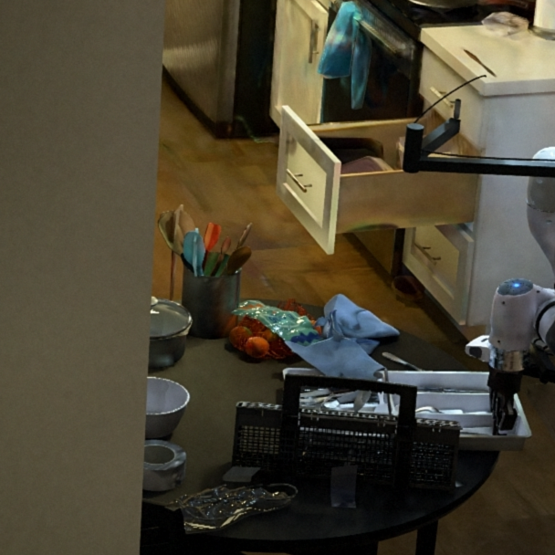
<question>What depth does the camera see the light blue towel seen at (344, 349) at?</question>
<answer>15.9 ft</answer>
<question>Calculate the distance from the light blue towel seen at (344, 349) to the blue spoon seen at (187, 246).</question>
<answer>1.4 ft</answer>
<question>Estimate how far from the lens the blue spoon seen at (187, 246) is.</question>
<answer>16.0 ft</answer>
